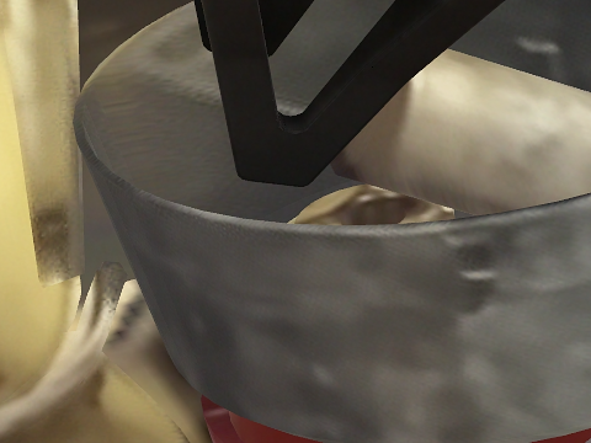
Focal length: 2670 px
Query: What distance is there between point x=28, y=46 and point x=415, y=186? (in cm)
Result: 15.8 cm
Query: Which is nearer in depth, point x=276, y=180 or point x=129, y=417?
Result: point x=276, y=180
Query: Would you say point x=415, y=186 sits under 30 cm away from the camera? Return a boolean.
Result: false
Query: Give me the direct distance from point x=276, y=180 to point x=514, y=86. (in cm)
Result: 6.1 cm
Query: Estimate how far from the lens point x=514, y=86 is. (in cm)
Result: 54.8 cm
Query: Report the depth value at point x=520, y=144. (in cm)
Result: 54.4 cm
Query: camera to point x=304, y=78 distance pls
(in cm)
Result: 62.1 cm
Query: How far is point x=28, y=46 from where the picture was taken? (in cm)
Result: 67.0 cm
